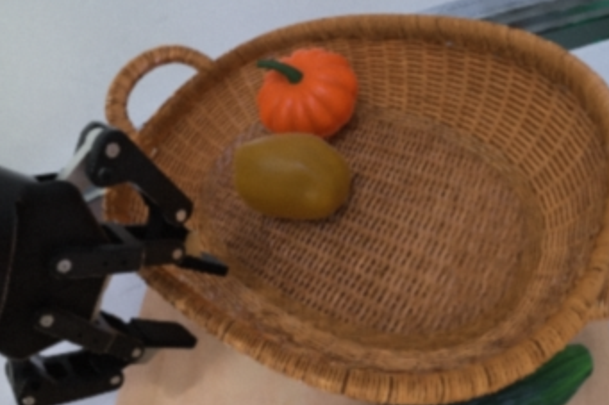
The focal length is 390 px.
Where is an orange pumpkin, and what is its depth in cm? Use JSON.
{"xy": [317, 79], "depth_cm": 28.6}
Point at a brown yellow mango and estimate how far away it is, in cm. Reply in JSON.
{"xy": [313, 166], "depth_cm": 24.6}
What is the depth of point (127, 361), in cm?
17.8
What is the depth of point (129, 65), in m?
0.312
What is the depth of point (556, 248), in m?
0.187
